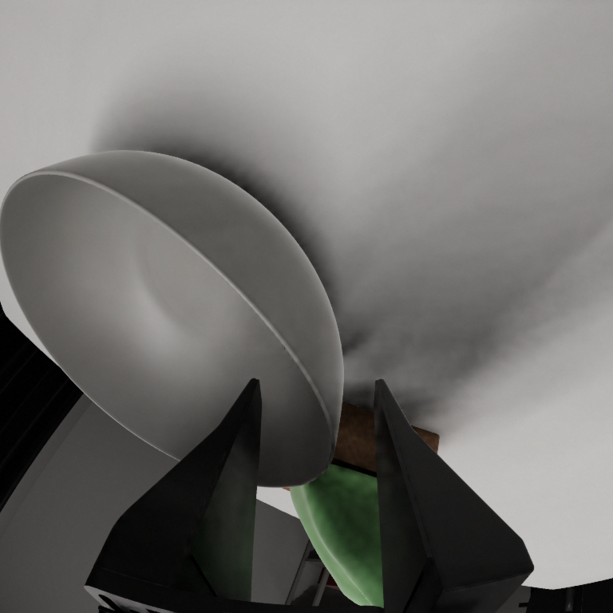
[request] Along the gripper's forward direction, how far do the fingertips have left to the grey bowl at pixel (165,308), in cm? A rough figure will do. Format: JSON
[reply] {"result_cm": 8}
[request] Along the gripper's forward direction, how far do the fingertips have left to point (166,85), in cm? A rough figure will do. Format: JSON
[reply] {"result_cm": 3}
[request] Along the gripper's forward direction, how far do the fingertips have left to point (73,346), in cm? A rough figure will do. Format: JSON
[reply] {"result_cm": 4}
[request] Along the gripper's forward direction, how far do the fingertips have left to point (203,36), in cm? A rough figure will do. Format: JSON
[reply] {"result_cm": 2}
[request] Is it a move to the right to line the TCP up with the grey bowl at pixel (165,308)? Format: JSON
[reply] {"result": false}
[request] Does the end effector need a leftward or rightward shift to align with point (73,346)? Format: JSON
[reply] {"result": "left"}
